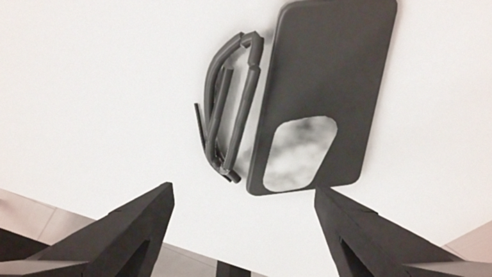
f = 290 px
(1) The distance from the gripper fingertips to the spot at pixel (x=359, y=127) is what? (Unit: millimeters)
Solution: 78 millimeters
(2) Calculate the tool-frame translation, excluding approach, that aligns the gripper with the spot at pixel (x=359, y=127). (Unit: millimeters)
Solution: Right 62 millimeters, up 21 millimeters
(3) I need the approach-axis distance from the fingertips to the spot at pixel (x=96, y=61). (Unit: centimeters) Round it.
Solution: 4 centimeters
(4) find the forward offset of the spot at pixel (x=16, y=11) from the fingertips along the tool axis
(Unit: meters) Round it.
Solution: 0.04 meters
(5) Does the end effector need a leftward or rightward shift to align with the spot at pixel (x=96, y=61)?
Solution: Left
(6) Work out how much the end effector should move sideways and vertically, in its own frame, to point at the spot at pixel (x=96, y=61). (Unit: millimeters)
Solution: Left 77 millimeters, up 57 millimeters
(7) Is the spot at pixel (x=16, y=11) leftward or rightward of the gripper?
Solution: Left
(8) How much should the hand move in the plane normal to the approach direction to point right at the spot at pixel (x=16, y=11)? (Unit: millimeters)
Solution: Left 106 millimeters, up 80 millimeters
